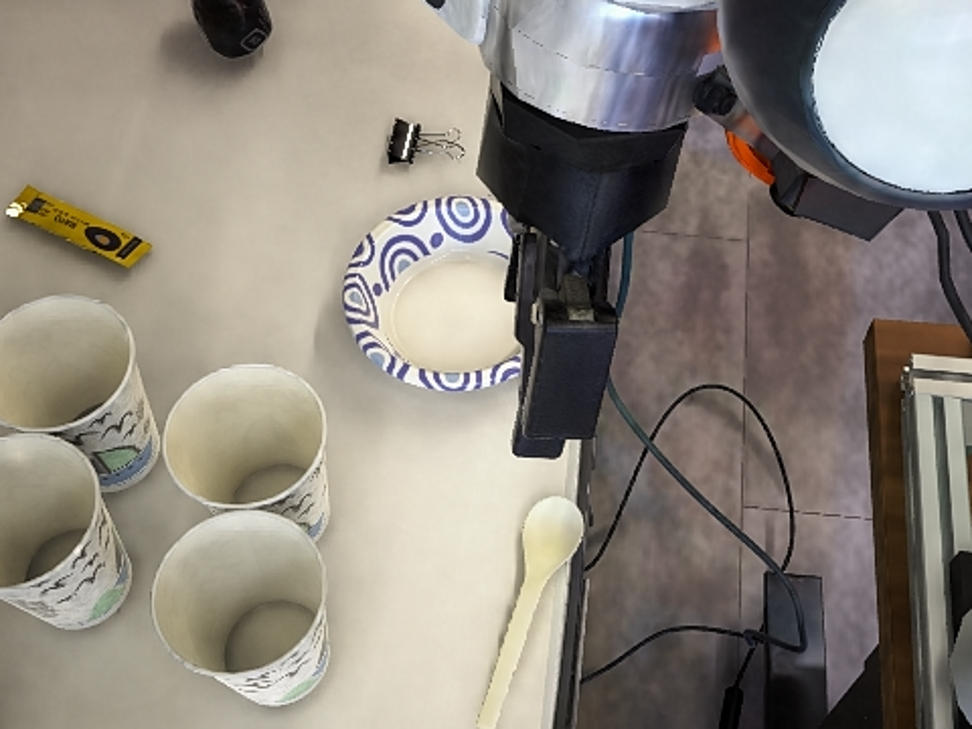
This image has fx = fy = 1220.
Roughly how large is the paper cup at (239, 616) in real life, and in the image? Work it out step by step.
Real size ≈ 9.6 cm
Opposite edges: (239, 510), (239, 692)
Size in pixels = 692 − 510 = 182 px
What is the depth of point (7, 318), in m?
0.695
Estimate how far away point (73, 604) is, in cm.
67.7
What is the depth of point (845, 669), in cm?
159.5
